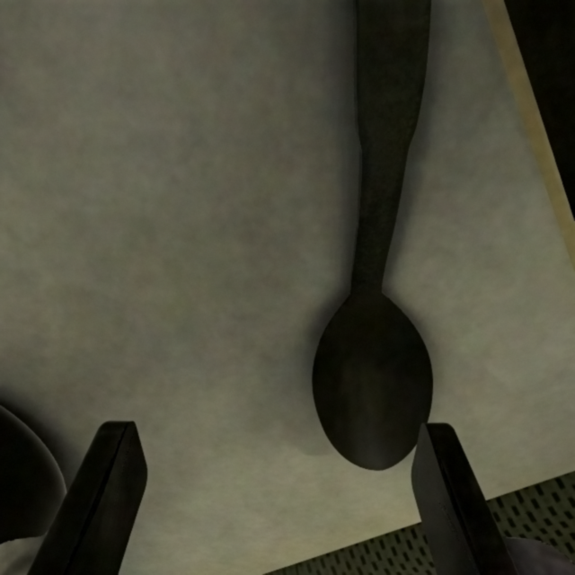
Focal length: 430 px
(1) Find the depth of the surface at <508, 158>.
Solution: 7.6 inches.
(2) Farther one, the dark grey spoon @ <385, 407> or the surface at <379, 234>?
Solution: The dark grey spoon @ <385, 407>.
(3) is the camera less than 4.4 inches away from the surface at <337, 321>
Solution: Nope.
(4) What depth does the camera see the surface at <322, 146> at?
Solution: 7.5 inches.
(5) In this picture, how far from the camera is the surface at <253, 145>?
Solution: 7.5 inches.
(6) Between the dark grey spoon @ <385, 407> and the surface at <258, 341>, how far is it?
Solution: 3.3 inches.
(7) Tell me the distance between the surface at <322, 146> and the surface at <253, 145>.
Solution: 1.2 inches.
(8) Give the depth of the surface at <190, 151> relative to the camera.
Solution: 7.5 inches.
